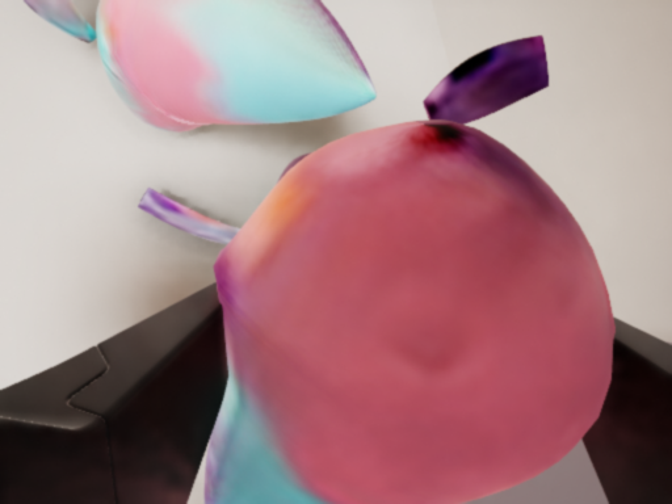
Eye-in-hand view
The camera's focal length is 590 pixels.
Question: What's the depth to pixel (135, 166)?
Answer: 26.0 cm or so.

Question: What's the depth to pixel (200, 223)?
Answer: 25.1 cm or so.

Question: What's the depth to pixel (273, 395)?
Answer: 9.0 cm or so.

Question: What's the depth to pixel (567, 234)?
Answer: 8.6 cm or so.

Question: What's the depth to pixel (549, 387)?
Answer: 8.0 cm or so.

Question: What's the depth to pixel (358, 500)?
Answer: 9.7 cm or so.

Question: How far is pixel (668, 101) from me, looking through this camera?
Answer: About 26.6 cm.

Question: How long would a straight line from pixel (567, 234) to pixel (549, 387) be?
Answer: Looks like 2.2 cm.

